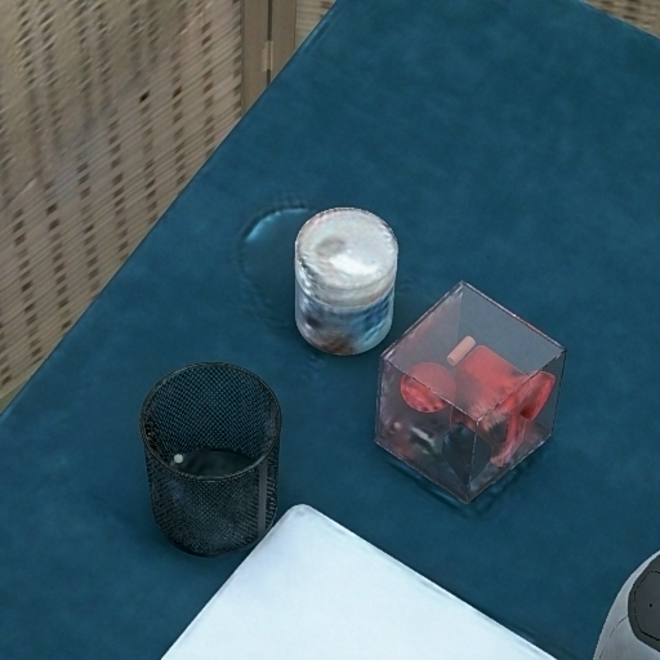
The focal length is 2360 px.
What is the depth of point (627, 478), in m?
1.58
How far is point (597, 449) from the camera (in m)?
1.60
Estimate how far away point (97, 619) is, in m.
1.51
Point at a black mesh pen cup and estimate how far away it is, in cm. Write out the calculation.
Pixel: (215, 507)
Endpoints: (210, 362), (210, 558)
Size in the image = 558 − 362 = 196 px
Actual size ≈ 13.0 cm
Distance = focal length × actual size / size in the image = 2360 × 13.0 / 196 = 156.5 cm
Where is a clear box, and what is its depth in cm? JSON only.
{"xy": [460, 370], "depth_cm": 150.9}
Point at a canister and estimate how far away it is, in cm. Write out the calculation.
Pixel: (373, 321)
Endpoints: (295, 313), (391, 319)
Size in the image = √((391 − 295)² + (319 − 313)²) = 96 px
Actual size ≈ 6.7 cm
Distance = focal length × actual size / size in the image = 2360 × 6.7 / 96 = 164.7 cm
